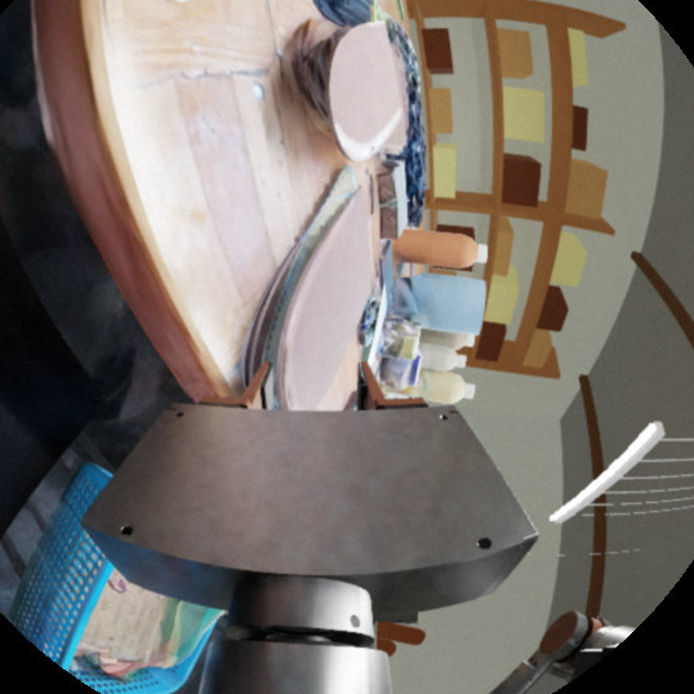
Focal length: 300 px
**Relative to the hand, does the blue plastic basket at (101, 481) fall on the left or right?**
left

**How far in front of the end effector tip, along its axis, is the blue plastic basket at (101, 481)? I need it in millimetres. Digits only.**
19

